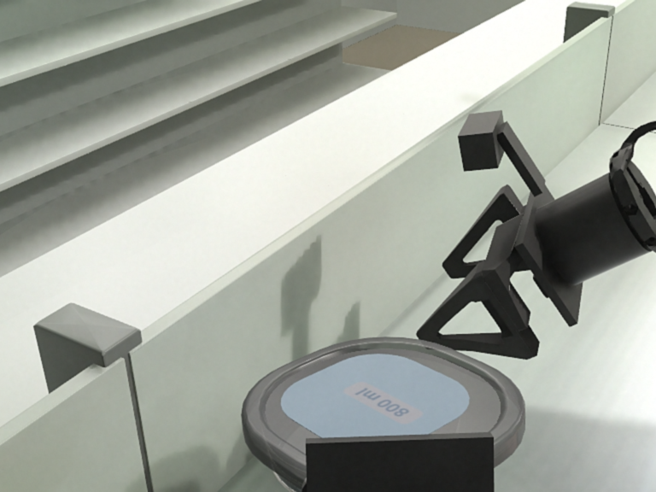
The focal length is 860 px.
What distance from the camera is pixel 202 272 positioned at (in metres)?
0.870

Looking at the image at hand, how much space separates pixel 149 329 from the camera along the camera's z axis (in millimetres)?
511

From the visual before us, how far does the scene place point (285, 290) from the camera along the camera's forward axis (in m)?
0.613

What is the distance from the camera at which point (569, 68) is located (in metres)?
1.034

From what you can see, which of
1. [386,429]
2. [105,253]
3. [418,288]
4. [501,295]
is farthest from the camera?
[105,253]

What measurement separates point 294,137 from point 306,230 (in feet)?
1.935

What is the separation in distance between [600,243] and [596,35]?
64.8 cm

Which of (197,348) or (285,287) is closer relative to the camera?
(197,348)

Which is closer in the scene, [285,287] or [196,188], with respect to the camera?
[285,287]

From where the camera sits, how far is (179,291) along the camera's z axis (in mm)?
838

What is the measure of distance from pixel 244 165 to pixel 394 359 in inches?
25.22

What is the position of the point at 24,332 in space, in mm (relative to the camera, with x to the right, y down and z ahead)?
(-274, 78, 783)

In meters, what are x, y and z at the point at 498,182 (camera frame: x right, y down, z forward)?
(0.184, -0.069, 0.923)

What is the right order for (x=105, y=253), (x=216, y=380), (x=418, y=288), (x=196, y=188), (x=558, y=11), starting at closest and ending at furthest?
(x=216, y=380) → (x=418, y=288) → (x=105, y=253) → (x=196, y=188) → (x=558, y=11)

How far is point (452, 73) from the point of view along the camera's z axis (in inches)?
56.06

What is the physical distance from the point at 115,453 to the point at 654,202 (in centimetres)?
37.0

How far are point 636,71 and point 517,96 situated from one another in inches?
19.97

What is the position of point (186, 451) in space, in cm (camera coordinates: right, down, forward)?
(-9.1, 13.3, 55.9)

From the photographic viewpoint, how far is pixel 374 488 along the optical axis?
0.297 metres

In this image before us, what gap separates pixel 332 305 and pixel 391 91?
2.425 feet

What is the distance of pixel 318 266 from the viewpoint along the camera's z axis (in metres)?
0.644

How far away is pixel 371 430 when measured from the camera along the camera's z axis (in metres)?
0.438

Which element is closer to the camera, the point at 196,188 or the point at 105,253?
the point at 105,253
